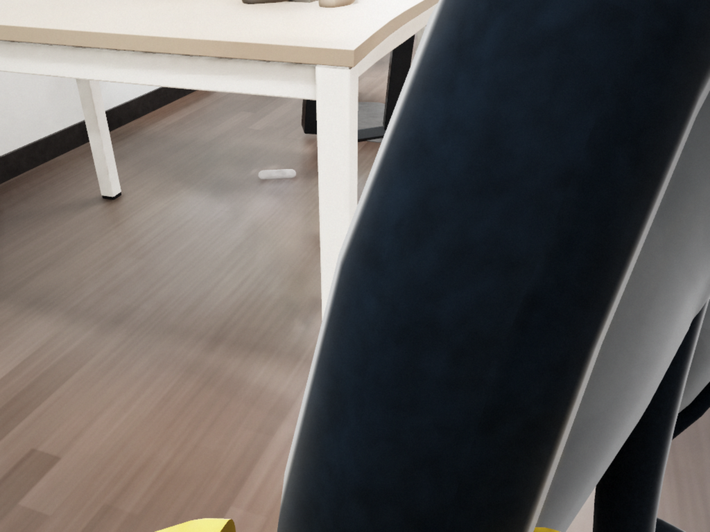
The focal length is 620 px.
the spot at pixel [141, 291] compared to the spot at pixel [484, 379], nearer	the spot at pixel [484, 379]
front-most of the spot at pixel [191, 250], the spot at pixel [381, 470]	the spot at pixel [381, 470]
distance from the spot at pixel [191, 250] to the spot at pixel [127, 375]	0.55 meters
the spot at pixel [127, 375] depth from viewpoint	1.36 meters
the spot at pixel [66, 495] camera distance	1.09 meters
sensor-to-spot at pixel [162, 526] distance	1.04 meters
